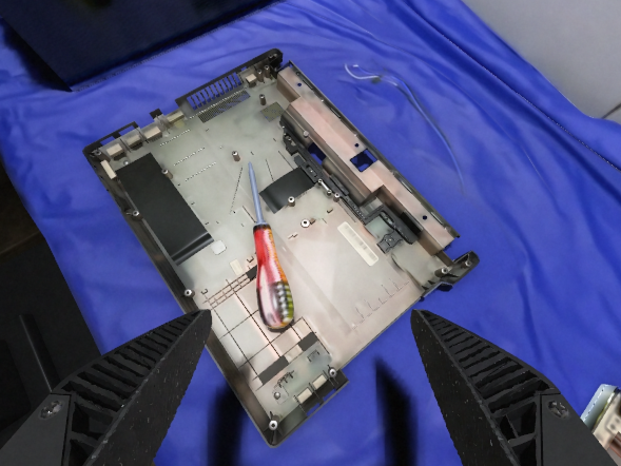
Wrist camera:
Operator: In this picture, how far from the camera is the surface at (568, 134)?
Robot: 12.3 inches
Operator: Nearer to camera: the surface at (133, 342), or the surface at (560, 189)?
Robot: the surface at (133, 342)
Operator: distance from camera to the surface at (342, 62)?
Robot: 14.3 inches
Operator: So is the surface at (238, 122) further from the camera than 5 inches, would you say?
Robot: yep
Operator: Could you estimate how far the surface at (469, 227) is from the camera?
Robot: 11.4 inches
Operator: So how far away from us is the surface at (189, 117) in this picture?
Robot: 12.9 inches
